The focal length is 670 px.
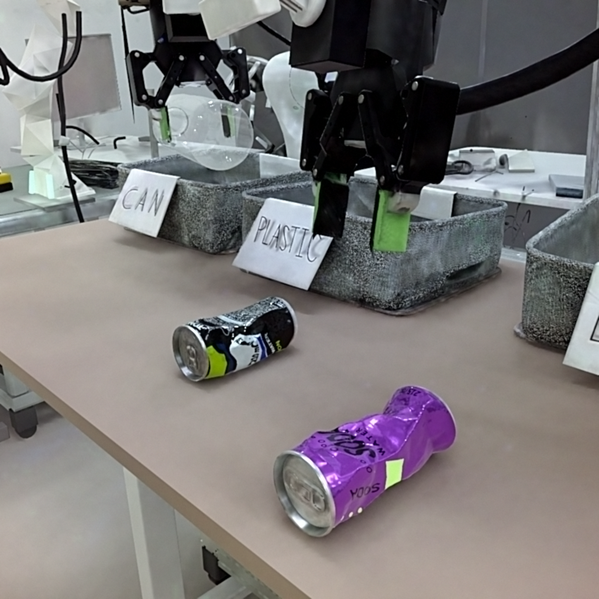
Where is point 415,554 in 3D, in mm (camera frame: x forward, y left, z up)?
(381, -66, -146)

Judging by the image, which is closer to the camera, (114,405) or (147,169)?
(114,405)

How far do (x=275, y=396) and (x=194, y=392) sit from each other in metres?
0.072

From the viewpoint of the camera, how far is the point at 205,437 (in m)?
0.506

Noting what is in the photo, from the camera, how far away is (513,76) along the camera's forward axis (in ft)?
1.494

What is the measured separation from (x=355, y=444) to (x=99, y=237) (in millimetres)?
799

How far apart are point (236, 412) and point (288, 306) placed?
135 mm

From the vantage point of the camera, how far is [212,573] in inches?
59.52

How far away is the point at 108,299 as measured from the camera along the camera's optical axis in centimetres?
80.6

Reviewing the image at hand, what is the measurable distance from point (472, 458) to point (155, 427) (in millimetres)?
241

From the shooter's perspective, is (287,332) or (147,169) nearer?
(287,332)

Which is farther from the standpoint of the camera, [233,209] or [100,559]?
[100,559]

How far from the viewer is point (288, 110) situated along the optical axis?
129.1 cm

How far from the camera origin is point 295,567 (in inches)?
14.74

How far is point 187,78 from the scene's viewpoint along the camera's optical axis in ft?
2.608

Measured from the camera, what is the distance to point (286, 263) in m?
0.759

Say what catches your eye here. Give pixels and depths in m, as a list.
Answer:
- violet can (305,489): 0.393 m
- black can (223,355): 0.583 m
- white paper (282,260): 0.765 m
- grey rectangular slab (567,183): 1.476 m
- large clear plastic bottle (204,136): 0.722 m

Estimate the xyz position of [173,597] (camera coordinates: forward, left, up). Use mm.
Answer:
(1328, 251, -593)
